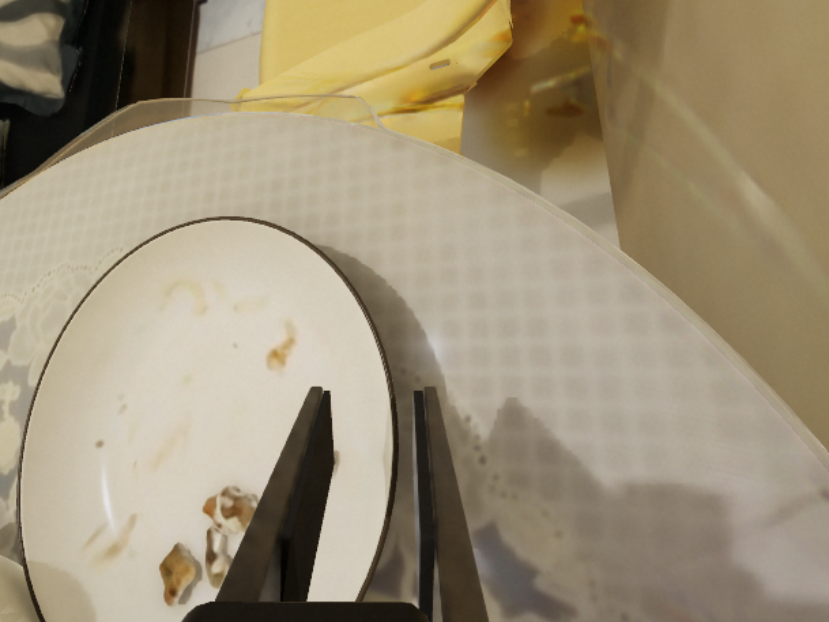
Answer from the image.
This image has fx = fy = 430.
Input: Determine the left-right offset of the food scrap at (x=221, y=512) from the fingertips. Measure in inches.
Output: 2.9 in to the left
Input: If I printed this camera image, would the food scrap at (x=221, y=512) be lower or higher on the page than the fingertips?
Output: lower
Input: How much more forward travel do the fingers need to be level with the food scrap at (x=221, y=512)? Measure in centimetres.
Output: 3.4 cm
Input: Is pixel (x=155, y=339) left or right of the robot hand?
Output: left
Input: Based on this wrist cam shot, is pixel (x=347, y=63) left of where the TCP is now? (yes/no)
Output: yes
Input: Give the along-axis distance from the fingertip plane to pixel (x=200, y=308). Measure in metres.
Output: 0.100 m
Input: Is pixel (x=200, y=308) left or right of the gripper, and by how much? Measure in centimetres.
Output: 10.1 cm to the left
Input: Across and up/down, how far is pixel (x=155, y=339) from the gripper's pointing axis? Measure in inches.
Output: 5.1 in to the left, then 0.8 in down
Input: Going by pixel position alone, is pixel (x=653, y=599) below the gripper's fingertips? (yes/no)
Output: yes
